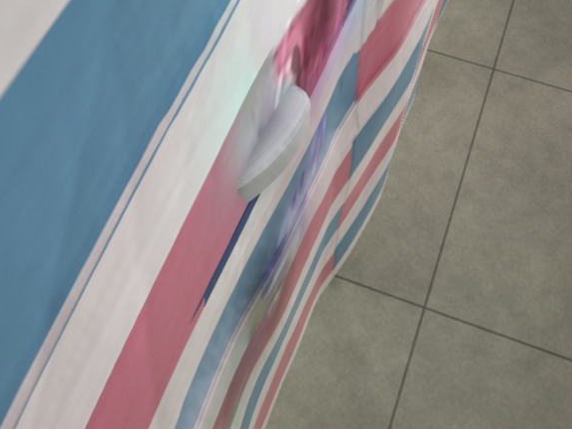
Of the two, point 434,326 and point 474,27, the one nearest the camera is point 434,326.
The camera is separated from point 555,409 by 95.3 cm.
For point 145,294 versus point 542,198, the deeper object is point 542,198.
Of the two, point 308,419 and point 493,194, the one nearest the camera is point 308,419.
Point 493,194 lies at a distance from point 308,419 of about 57.1 cm.
